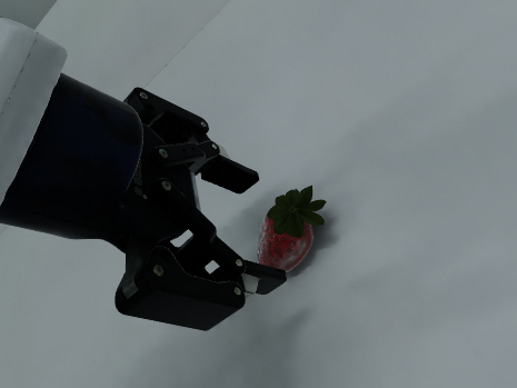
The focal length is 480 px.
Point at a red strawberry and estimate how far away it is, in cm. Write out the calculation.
Position in the image: (288, 224)
Opposite edges: (265, 213), (312, 240)
Size in pixels = √((312 − 265)² + (240 − 213)²) = 54 px
Physical size ≈ 3.8 cm
Depth = focal length × physical size ÷ size in pixels = 480 × 3.8 ÷ 54 = 33.8 cm
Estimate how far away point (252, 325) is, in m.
0.36
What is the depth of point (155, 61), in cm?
64.2
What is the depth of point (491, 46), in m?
0.31
